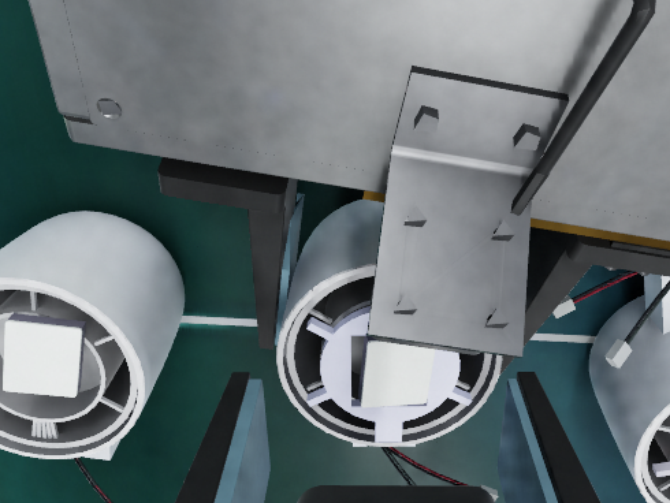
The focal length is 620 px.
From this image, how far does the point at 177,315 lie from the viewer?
0.208 metres

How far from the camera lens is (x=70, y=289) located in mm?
167

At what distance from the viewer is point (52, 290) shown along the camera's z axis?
165 mm

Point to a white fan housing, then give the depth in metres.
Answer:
(89, 357), 0.192 metres

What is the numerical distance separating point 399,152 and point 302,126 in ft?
0.061

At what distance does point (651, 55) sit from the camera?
0.096 meters

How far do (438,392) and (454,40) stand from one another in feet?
0.337

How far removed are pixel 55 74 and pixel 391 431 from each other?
12.3 centimetres

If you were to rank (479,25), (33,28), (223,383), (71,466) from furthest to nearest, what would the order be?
(71,466)
(223,383)
(33,28)
(479,25)

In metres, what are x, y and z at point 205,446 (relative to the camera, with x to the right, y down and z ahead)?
(-0.026, 0.039, 0.126)

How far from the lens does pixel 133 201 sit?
21.1cm

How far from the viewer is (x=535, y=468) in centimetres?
11.9

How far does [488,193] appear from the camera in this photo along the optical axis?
113 millimetres

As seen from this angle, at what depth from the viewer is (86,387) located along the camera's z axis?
198 mm

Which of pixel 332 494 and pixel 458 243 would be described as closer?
pixel 332 494

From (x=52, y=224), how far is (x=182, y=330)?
0.197ft

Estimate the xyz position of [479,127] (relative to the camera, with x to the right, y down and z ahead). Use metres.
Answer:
(0.025, -0.022, 0.108)

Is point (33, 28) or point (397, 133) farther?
point (33, 28)
